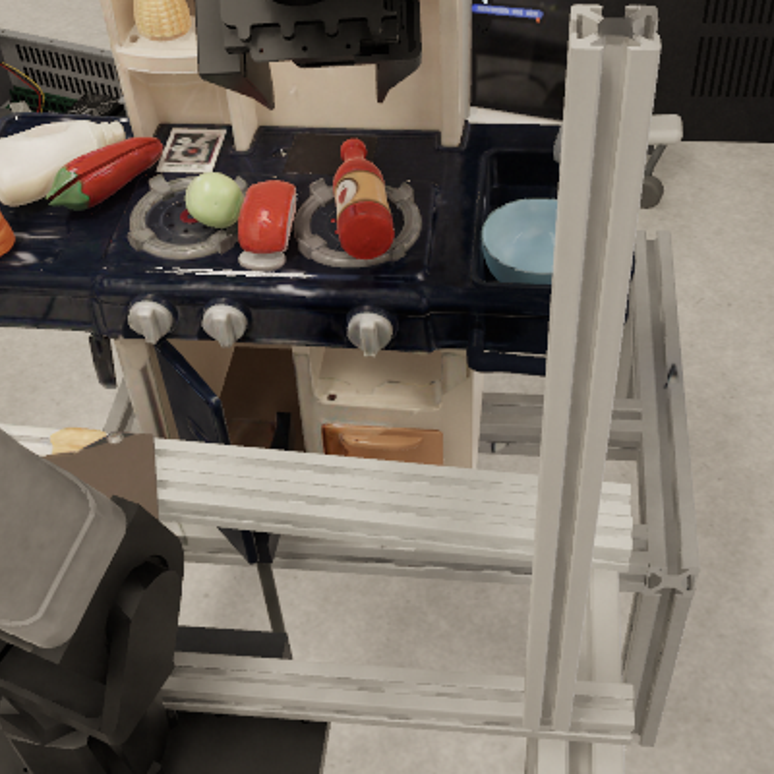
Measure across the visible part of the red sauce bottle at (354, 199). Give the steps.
Actual size ≈ 3.0 cm
Edge pixels: (336, 202), (386, 195)
Apparent size = sqrt((386 - 336)^2 + (202 - 195)^2) = 50 px
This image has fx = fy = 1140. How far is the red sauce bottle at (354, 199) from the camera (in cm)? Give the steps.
Distance from the camera = focal length * actual size / apparent size = 1140 * 3.0 / 50 = 68.4 cm
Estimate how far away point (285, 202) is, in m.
0.689
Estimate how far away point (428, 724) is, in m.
0.497
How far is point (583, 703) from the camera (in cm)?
49.2
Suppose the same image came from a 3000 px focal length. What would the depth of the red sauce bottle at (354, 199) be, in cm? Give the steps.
Distance from the camera = focal length * actual size / apparent size = 3000 * 3.0 / 50 = 180.0 cm
